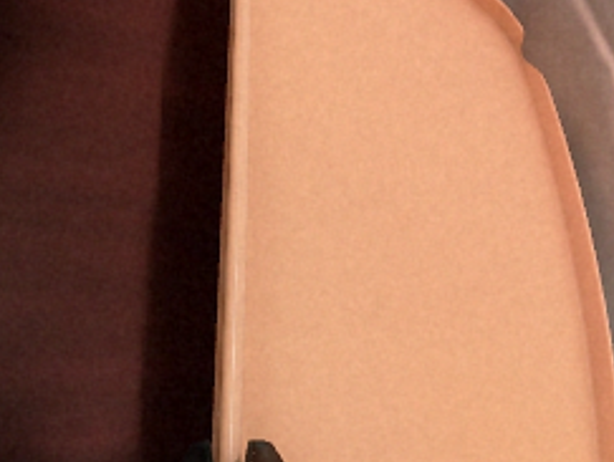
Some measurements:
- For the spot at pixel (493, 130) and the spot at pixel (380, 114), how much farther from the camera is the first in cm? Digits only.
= 6.5
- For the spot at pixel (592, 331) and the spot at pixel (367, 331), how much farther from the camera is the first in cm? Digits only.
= 10.1
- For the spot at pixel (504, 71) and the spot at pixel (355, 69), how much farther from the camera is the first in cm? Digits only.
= 10.9
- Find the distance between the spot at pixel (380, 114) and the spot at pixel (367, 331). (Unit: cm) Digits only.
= 7.5
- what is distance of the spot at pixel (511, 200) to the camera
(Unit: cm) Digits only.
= 23.1
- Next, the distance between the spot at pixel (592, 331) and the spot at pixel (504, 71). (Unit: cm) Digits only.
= 14.3
